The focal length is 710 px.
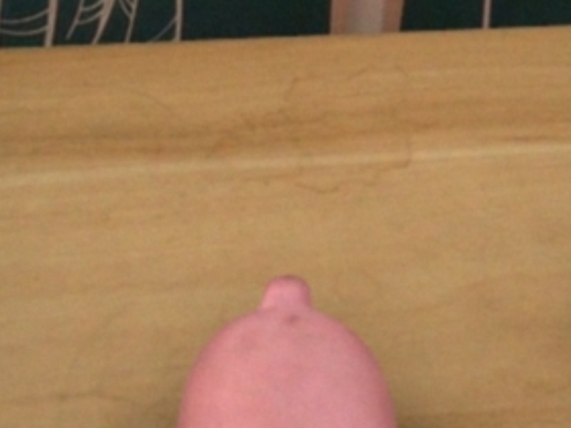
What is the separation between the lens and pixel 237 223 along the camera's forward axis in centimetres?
15.7

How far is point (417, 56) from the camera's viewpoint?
0.660 ft

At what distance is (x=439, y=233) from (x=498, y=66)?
0.219 ft

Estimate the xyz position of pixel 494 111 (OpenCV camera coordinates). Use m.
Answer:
(0.054, -0.026, 0.184)

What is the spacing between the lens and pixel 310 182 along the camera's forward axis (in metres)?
0.17

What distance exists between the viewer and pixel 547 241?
15.3cm

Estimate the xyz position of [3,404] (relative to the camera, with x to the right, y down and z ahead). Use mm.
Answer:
(-51, 35, 126)

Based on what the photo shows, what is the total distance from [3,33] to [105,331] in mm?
408

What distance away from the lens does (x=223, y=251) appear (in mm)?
152

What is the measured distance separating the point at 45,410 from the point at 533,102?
0.14 meters

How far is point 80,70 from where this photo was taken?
0.20m

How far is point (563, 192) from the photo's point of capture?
16.3 centimetres

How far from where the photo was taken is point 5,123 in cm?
18.2

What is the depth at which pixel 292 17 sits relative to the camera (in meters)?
0.45

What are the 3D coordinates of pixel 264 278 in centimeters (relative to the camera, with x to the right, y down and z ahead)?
(-0.4, 1.4, 14.6)

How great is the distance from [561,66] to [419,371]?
0.11m
